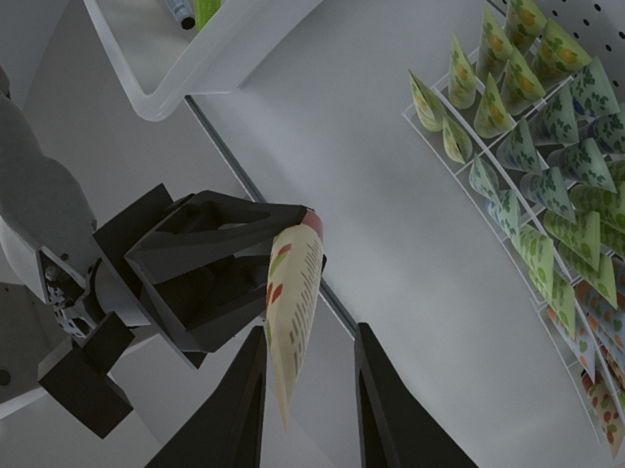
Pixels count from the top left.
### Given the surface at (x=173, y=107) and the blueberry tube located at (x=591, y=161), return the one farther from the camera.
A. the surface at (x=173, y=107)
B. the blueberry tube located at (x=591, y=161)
A. the surface at (x=173, y=107)

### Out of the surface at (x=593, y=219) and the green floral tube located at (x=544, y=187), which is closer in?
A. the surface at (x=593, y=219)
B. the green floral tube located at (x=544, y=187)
A. the surface at (x=593, y=219)

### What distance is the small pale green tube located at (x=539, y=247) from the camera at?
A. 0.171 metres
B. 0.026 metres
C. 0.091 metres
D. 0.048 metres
A. 0.171 metres

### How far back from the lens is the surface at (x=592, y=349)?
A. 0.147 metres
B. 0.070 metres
A. 0.147 metres

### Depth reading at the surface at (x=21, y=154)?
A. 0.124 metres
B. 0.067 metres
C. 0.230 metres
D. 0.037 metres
C. 0.230 metres

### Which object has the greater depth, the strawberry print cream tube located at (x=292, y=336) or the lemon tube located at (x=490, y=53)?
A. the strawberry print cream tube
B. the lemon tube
B. the lemon tube

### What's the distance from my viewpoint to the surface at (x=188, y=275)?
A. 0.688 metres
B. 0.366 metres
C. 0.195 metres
C. 0.195 metres

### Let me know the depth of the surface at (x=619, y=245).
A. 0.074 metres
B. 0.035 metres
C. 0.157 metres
C. 0.157 metres

